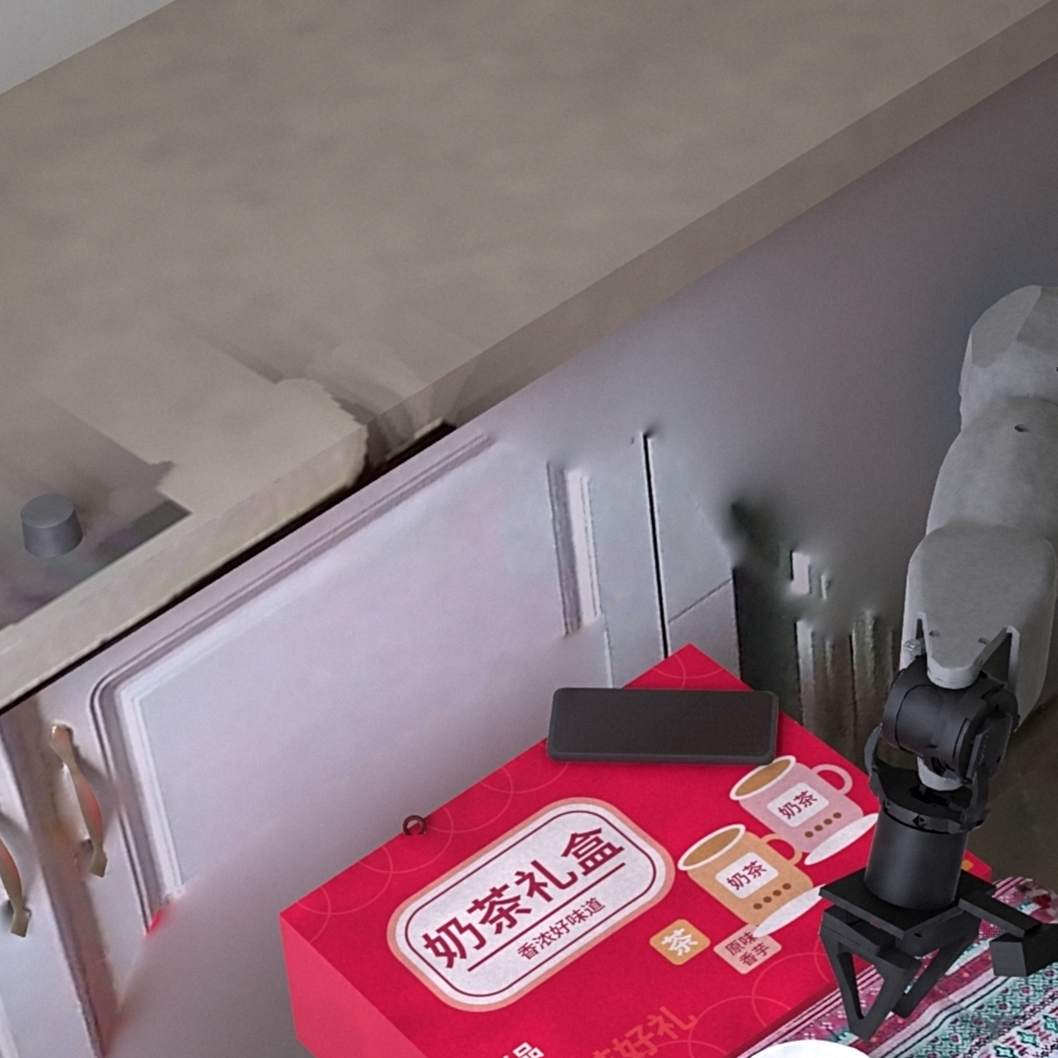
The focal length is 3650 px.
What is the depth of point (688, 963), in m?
2.495
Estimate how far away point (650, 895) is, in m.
2.546
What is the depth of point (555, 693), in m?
2.700
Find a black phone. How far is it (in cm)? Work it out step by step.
Pixel: (624, 731)
Endpoints: (549, 723), (777, 728)
Apparent size = sqrt((777 - 549)^2 + (728 - 723)^2) = 228 px
True size: about 16.6 cm
Depth = focal length * true size / apparent size = 3650 * 16.6 / 228 = 265.7 cm
